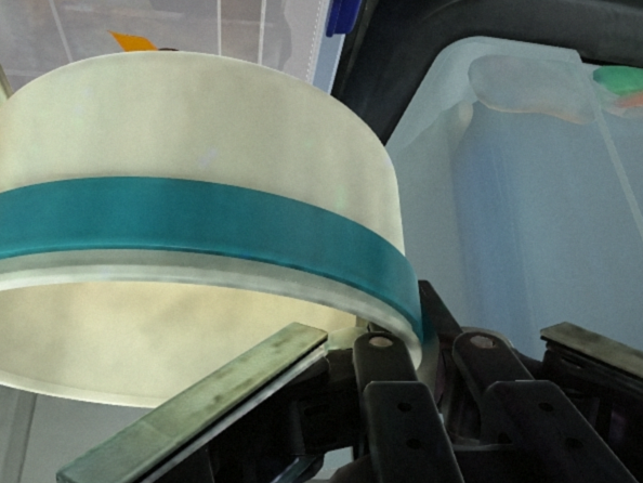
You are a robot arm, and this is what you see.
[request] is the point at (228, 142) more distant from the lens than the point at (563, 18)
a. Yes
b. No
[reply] b.
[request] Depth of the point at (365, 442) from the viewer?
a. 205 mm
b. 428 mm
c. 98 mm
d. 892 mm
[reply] c.
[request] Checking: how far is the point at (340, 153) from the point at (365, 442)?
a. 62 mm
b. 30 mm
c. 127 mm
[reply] a.
